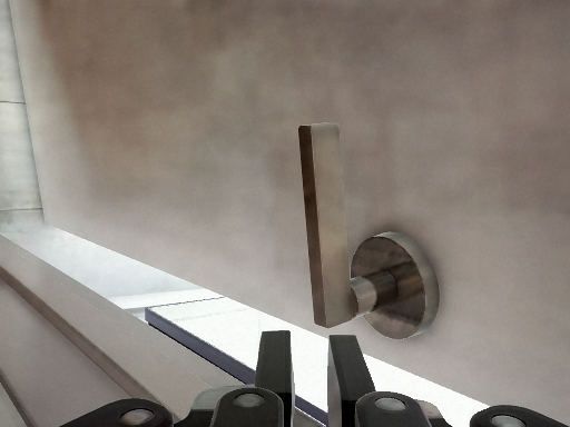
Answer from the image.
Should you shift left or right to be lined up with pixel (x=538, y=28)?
right
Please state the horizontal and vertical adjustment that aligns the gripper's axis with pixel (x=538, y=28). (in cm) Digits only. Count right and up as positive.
11.3, 10.8
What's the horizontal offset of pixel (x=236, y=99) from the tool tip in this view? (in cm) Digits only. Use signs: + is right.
-4.7
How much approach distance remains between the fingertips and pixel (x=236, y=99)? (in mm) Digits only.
374
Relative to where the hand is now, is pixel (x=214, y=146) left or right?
left
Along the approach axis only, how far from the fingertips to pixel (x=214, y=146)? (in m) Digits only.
0.415
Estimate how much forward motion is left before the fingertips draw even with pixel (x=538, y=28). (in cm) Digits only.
14.7
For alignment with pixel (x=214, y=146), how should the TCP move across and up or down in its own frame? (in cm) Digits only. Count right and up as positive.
-7.1, 4.6
